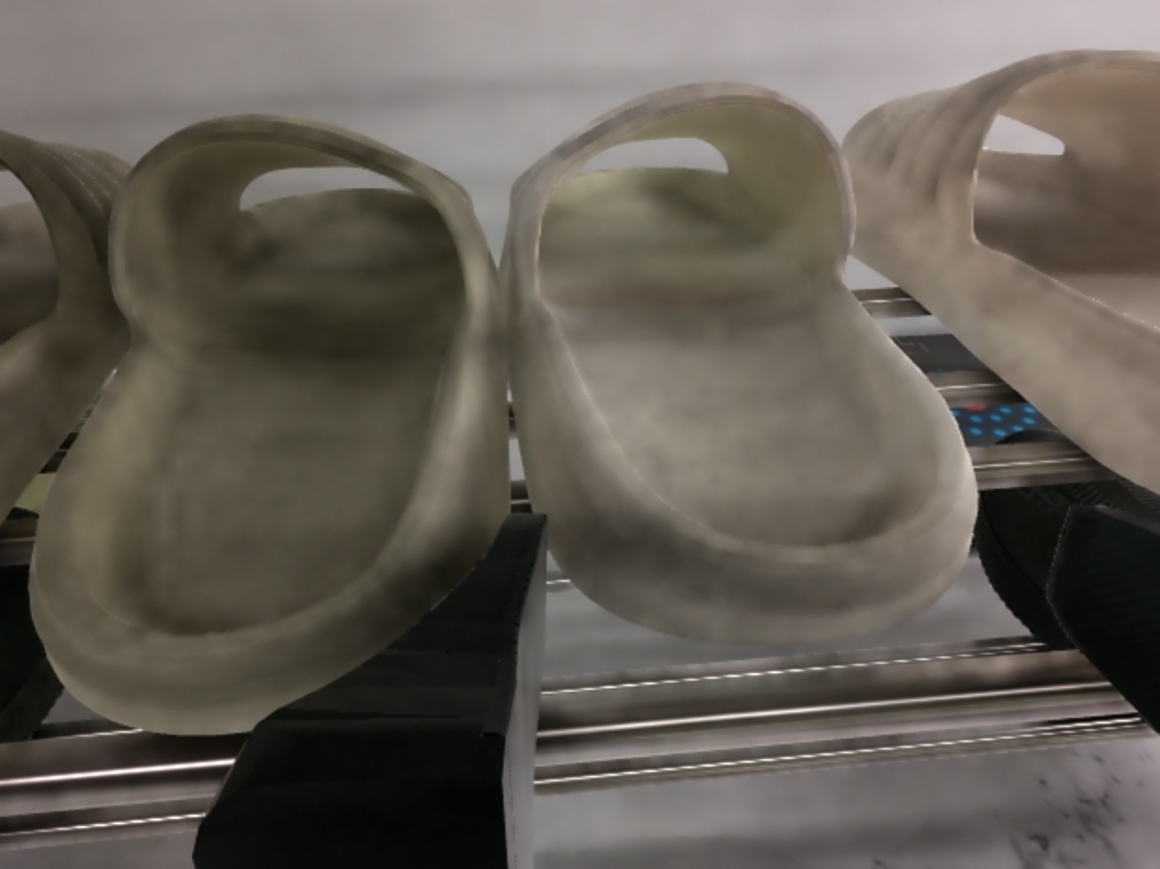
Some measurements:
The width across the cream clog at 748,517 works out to 96 mm.
